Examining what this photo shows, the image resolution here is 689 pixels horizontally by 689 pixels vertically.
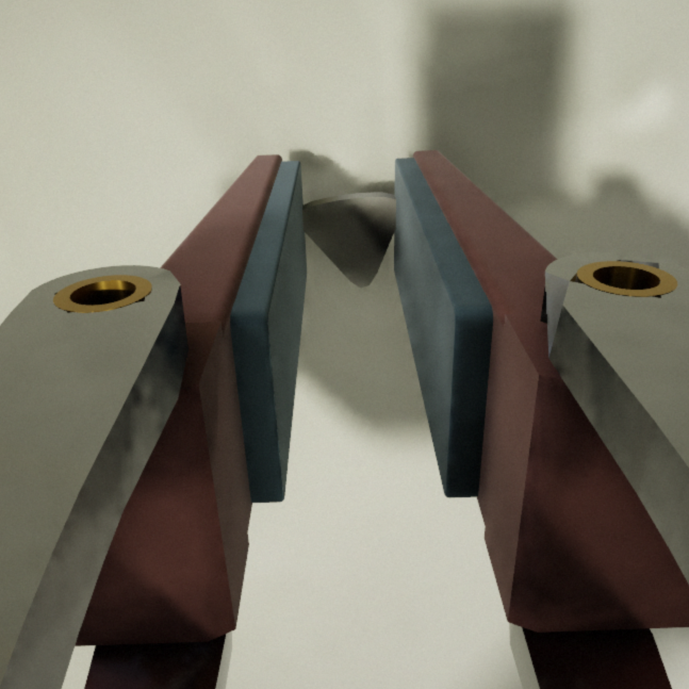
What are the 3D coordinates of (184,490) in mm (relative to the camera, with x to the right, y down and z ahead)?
(-10, 10, 43)

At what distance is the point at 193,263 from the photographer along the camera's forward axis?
2.37 inches

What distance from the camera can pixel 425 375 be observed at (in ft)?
0.238

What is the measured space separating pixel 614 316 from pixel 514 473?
0.59 inches

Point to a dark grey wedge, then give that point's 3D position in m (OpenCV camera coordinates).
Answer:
(351, 230), at (0.001, -0.019, 0.106)

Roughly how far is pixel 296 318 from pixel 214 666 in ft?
0.147

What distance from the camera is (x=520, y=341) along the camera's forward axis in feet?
0.144

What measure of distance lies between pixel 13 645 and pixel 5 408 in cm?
1.4

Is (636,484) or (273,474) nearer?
(636,484)

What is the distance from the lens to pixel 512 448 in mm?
47

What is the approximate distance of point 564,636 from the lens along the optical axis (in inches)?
1.95

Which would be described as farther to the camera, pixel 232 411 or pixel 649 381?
pixel 232 411

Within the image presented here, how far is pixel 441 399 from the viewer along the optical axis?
0.061 metres

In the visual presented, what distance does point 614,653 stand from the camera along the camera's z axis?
4.8 centimetres

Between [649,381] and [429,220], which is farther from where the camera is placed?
[429,220]

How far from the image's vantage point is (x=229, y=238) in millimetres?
67

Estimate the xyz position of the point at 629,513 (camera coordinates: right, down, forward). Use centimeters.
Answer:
(1.9, 1.1, 4.4)
